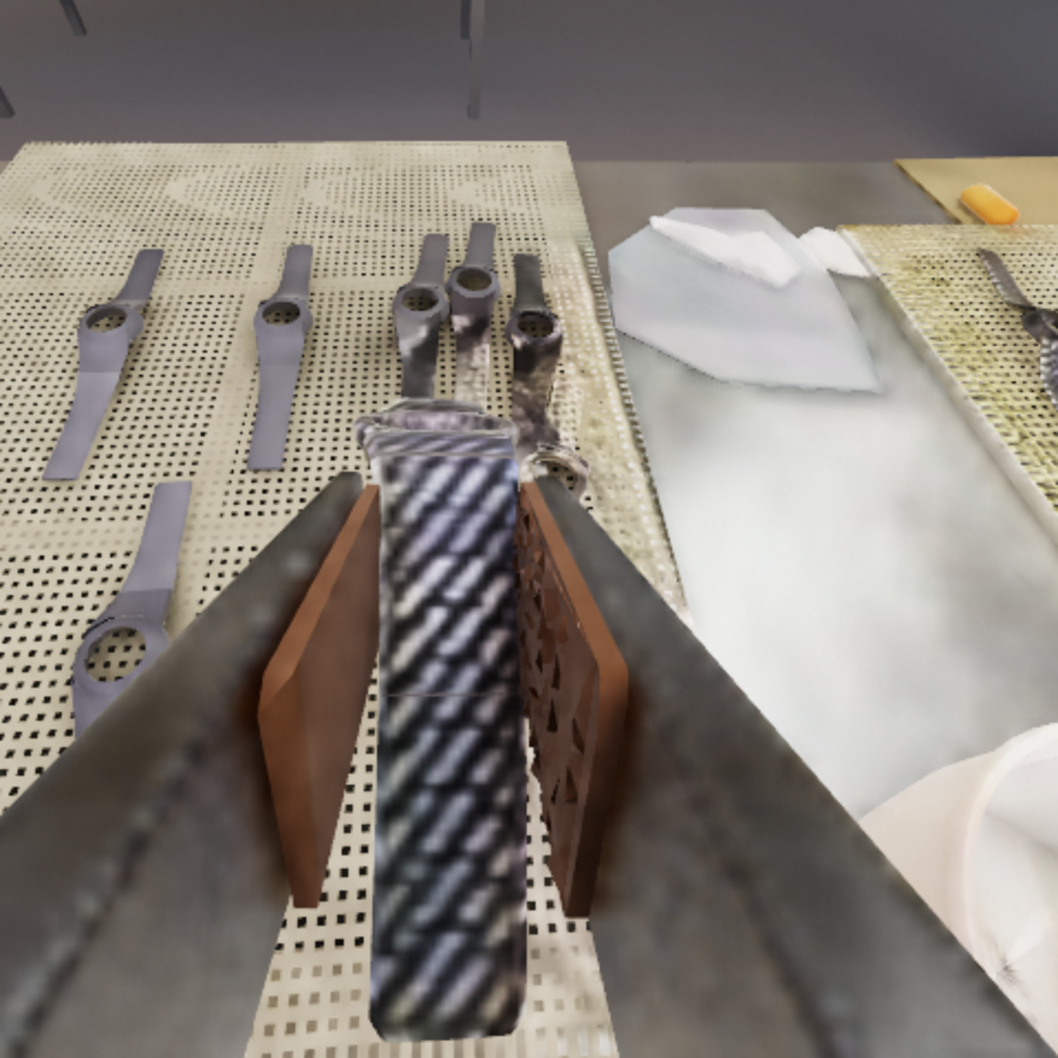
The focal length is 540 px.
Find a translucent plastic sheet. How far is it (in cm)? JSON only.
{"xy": [785, 331], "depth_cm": 37.1}
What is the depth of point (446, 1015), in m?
0.065
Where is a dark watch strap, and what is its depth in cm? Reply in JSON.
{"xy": [530, 389], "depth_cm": 32.4}
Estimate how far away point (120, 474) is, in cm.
29.2
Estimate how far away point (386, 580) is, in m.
0.078
